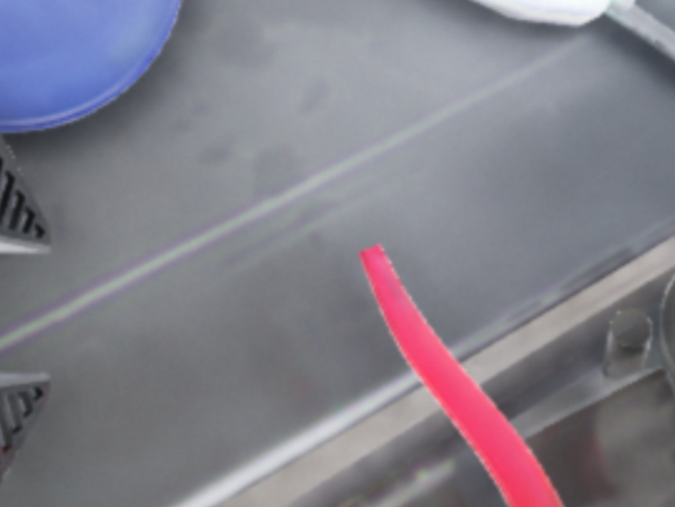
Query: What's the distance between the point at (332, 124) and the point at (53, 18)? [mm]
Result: Around 61 mm
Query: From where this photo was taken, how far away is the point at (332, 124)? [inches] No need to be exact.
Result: Around 10 in
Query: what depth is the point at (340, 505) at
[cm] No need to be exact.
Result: Around 25 cm
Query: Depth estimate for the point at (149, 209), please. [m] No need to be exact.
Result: Around 0.24 m
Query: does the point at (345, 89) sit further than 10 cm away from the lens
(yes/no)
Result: Yes
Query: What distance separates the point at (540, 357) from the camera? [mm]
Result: Around 288 mm
